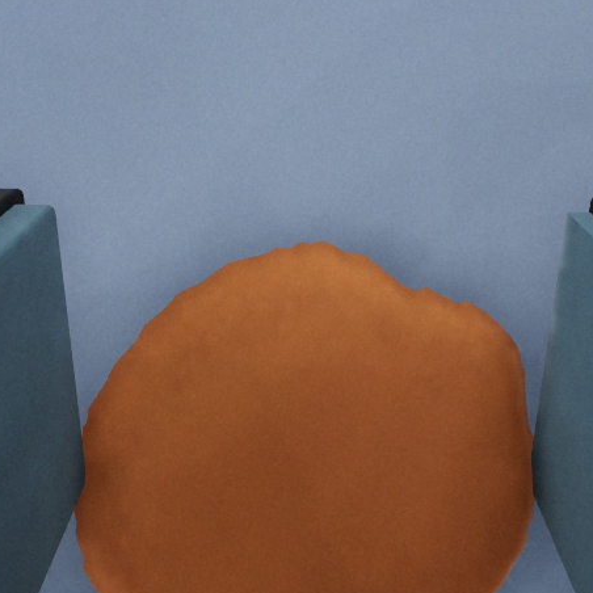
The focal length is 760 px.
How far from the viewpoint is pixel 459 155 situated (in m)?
0.11

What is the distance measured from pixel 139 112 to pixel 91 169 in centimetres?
1.2

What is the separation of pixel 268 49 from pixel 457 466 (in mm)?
73

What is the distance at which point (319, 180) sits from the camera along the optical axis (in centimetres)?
11.4

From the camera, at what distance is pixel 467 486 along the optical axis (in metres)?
0.07

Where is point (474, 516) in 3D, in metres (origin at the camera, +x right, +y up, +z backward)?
(0.017, -0.021, -0.071)

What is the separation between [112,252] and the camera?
11.4cm

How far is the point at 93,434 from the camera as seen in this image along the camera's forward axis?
0.248 ft

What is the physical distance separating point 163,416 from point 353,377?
1.8 cm

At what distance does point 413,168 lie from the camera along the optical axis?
114 mm

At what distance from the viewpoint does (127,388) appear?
0.07 m

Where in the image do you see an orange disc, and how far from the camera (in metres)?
(344,539), 0.071 metres

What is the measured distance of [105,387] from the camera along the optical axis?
0.252 feet

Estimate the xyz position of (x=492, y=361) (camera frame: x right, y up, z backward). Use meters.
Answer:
(0.019, -0.006, -0.073)

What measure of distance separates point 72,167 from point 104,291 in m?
0.02
